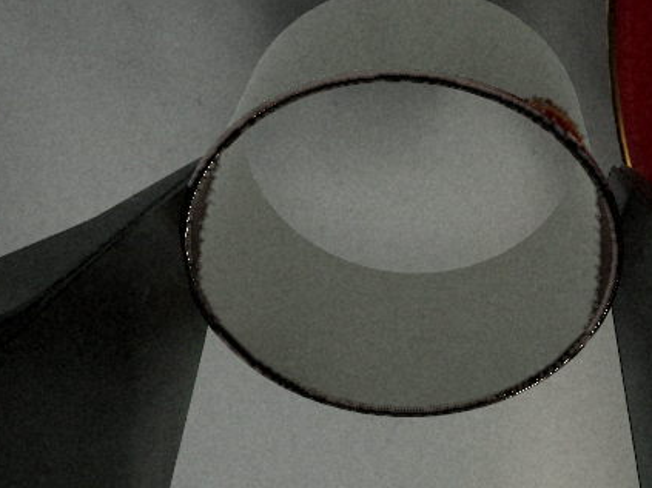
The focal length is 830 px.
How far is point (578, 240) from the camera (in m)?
0.15
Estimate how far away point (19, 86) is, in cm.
18.2
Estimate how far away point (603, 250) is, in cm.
13.3
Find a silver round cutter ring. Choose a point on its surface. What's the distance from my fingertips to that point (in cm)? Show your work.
Where the fingertips would meet: pixel (407, 154), depth ≈ 14.3 cm
Silver round cutter ring: pixel (255, 277), depth ≈ 15.0 cm
Forward = object depth − fingertip depth = 15.0 − 14.3 = 0.7 cm
Right of the fingertips ≈ -2.8 cm
Down from the fingertips ≈ 2.2 cm
Total distance = √(forward² + right² + down²) = √(0.7² + (-2.8)² + 2.2²) = 3.6 cm
